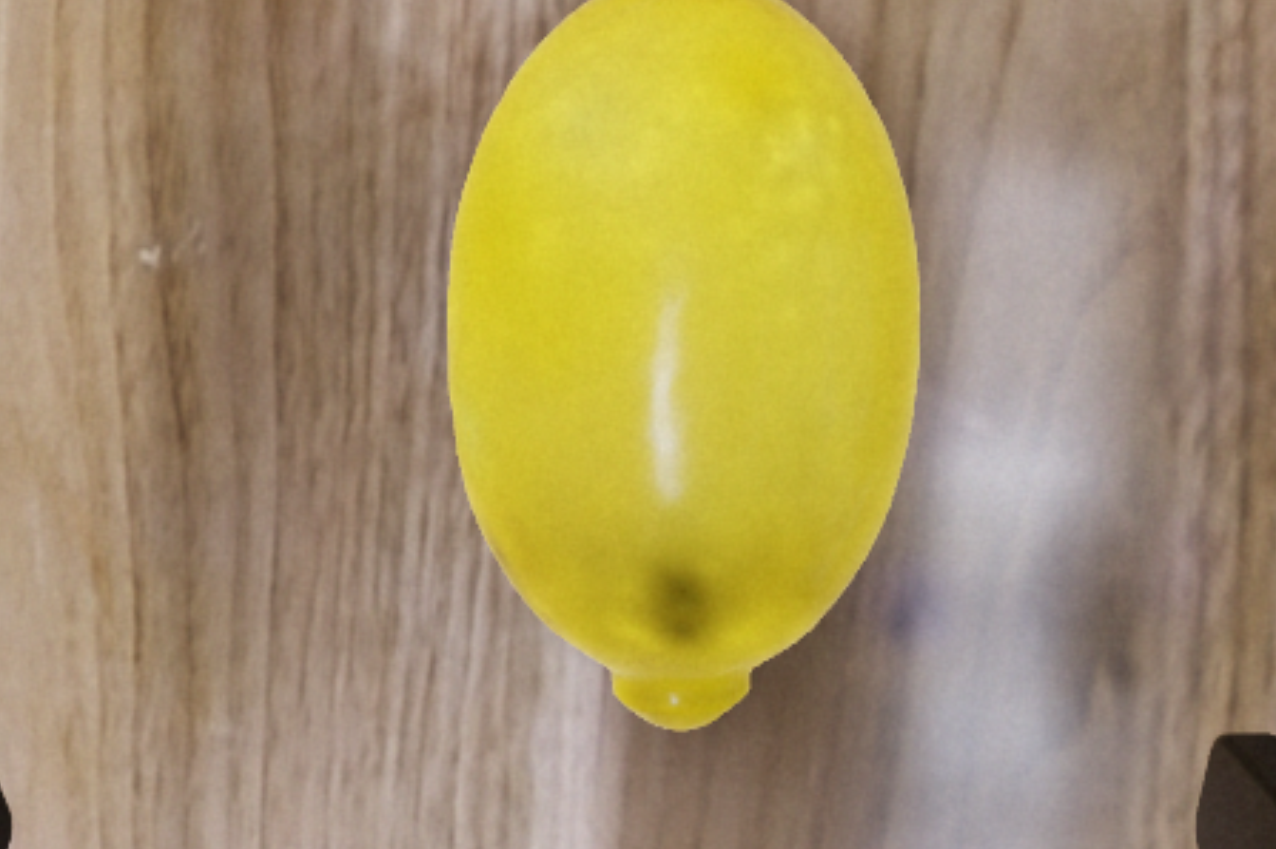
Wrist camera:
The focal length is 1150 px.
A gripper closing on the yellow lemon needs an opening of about 0.064 m.
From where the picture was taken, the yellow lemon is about 0.116 m away.
